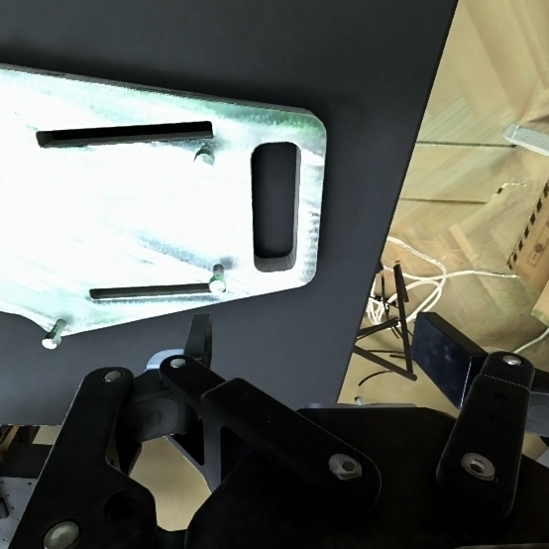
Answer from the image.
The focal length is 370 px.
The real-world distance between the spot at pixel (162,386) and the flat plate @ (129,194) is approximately 0.155 metres.
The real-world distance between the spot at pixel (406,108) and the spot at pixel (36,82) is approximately 0.211 metres.
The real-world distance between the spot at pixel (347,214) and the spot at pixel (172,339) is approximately 0.178 metres.
